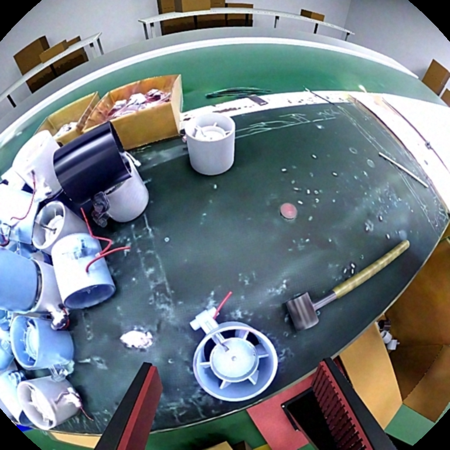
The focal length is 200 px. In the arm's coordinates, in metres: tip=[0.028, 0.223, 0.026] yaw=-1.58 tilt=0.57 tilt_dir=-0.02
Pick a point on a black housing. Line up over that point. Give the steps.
Black housing: pixel (98, 163)
Going straight down, the gripper lands at: (234, 353)
Gap right in the picture ≈ -0.102 m
Gap up in the picture ≈ 0.128 m
Picture right, in the arm's axes = (cos(yaw), sin(yaw)) = (cos(-1.58), sin(-1.58)) = (-0.009, -1.000)
Picture up, in the arm's axes = (-sin(yaw), cos(yaw)) = (1.000, -0.009)
Move = gap right × picture right + gap up × picture up = -0.102 × (-0.009, -1.000) + 0.128 × (1.000, -0.009) = (0.129, 0.101) m
New position = tip + move = (0.028, 0.223) + (0.129, 0.101) = (0.157, 0.324) m
Length of the move = √(0.129² + 0.101²) = 0.164 m
Already lined up (within 0.02 m)? 0.164 ≥ 0.02, so no
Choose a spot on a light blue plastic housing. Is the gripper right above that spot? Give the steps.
Light blue plastic housing: pixel (236, 361)
Going straight down, the gripper lands at: (234, 353)
Gap right in the picture ≈ 0.001 m
Gap up in the picture ≈ -0.006 m
Picture right, in the arm's axes = (cos(yaw), sin(yaw)) = (cos(-1.58), sin(-1.58)) = (-0.009, -1.000)
Picture up, in the arm's axes = (-sin(yaw), cos(yaw)) = (1.000, -0.009)
Move = gap right × picture right + gap up × picture up = 0.001 × (-0.009, -1.000) + (-0.006) × (1.000, -0.009) = (-0.006, -0.001) m
New position = tip + move = (0.028, 0.223) + (-0.006, -0.001) = (0.022, 0.222) m
Length of the move = √((-0.006)² + (-0.001)²) = 0.006 m
Lined up (within 0.02 m)? 0.006 < 0.02, so yes
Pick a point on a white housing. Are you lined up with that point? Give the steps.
White housing: pixel (43, 181)
Going straight down, the gripper lands at: (234, 353)
Gap right in the picture ≈ -0.193 m
Gap up in the picture ≈ 0.134 m
Picture right, in the arm's axes = (cos(yaw), sin(yaw)) = (cos(-1.58), sin(-1.58)) = (-0.009, -1.000)
Picture up, in the arm's axes = (-sin(yaw), cos(yaw)) = (1.000, -0.009)
Move = gap right × picture right + gap up × picture up = -0.193 × (-0.009, -1.000) + 0.134 × (1.000, -0.009) = (0.136, 0.192) m
New position = tip + move = (0.028, 0.223) + (0.136, 0.192) = (0.164, 0.415) m
Length of the move = √(0.136² + 0.192²) = 0.235 m
Lined up (within 0.02 m)? 0.235 ≥ 0.02, so no
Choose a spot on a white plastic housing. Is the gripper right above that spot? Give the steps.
White plastic housing: pixel (68, 386)
Going straight down, the gripper lands at: (234, 353)
Gap right in the picture ≈ -0.179 m
Gap up in the picture ≈ -0.077 m
Picture right, in the arm's axes = (cos(yaw), sin(yaw)) = (cos(-1.58), sin(-1.58)) = (-0.009, -1.000)
Picture up, in the arm's axes = (-sin(yaw), cos(yaw)) = (1.000, -0.009)
Move = gap right × picture right + gap up × picture up = -0.179 × (-0.009, -1.000) + (-0.077) × (1.000, -0.009) = (-0.075, 0.180) m
New position = tip + move = (0.028, 0.223) + (-0.075, 0.180) = (-0.047, 0.403) m
Length of the move = √((-0.075)² + 0.180²) = 0.195 m
Lined up (within 0.02 m)? 0.195 ≥ 0.02, so no
